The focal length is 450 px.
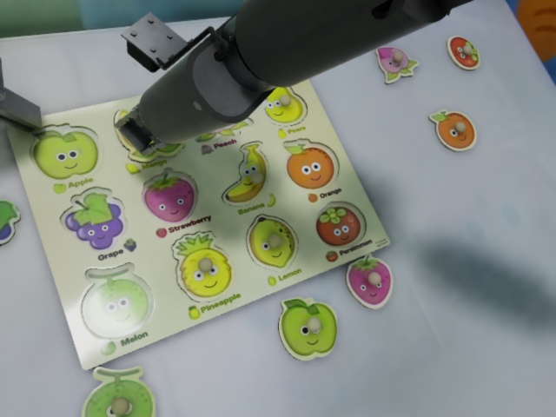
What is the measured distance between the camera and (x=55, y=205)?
37.6 cm

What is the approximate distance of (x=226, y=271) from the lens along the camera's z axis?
39.5 centimetres

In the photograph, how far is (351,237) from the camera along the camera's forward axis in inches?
17.45

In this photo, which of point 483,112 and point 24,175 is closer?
point 24,175

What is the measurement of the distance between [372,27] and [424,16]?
1.8 centimetres

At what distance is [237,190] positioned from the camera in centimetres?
42.5

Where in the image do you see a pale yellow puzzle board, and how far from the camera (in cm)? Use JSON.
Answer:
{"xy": [122, 261], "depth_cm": 37.5}

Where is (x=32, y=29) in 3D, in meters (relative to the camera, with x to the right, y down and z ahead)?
(-0.244, -0.179, 0.445)

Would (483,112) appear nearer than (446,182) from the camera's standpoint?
No

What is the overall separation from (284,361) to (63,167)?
25.7 cm

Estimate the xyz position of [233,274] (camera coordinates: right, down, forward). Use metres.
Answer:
(-0.040, 0.059, 0.395)

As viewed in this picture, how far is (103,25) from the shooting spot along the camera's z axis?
46.8 cm

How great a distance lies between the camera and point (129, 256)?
0.38 m

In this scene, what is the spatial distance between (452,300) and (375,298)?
0.09 metres

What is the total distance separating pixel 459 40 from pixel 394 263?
33.3 centimetres

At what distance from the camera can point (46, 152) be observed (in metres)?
0.39

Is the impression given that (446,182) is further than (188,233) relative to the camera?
Yes

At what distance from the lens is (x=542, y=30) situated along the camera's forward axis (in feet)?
2.12
